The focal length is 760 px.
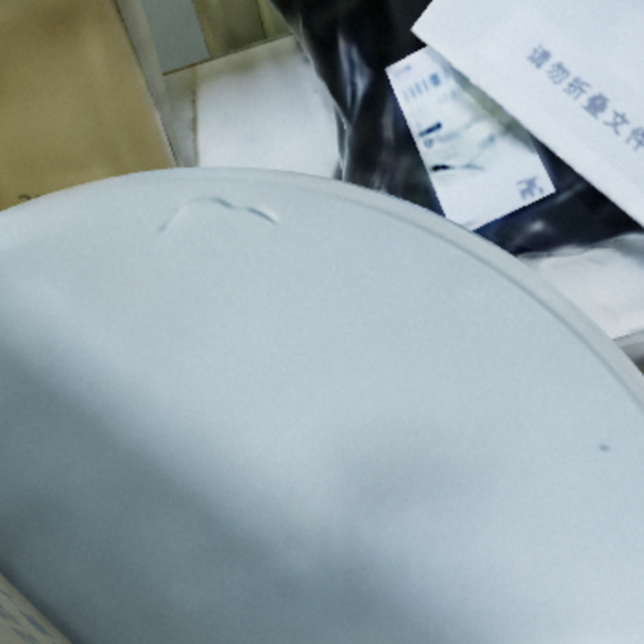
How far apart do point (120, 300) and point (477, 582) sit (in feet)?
0.830

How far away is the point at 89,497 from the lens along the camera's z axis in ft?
1.244

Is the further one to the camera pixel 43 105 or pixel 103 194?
pixel 43 105

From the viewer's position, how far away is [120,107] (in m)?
0.558

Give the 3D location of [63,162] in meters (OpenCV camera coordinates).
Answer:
(-0.199, -0.121, 0.581)

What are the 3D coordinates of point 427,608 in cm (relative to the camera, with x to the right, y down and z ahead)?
(4.7, 12.7, 33.0)

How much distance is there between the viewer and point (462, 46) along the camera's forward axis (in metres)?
0.529

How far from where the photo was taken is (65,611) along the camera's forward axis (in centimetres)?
34.8

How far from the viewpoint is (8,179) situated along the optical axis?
0.579 m

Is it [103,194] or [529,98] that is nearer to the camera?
[103,194]

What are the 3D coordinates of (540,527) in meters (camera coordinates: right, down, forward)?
(0.097, 0.093, 0.344)

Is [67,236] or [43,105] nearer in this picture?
[67,236]

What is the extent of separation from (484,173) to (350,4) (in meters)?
0.166

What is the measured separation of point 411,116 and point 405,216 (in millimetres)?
131

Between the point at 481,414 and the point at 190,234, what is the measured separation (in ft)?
0.671

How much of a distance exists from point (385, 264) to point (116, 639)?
24.2 cm

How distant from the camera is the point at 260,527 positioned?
0.360 meters

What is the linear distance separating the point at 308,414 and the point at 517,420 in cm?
10.2

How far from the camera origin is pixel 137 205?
482mm

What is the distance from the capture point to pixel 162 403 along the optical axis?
40.3cm

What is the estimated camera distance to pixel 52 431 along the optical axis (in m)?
0.403
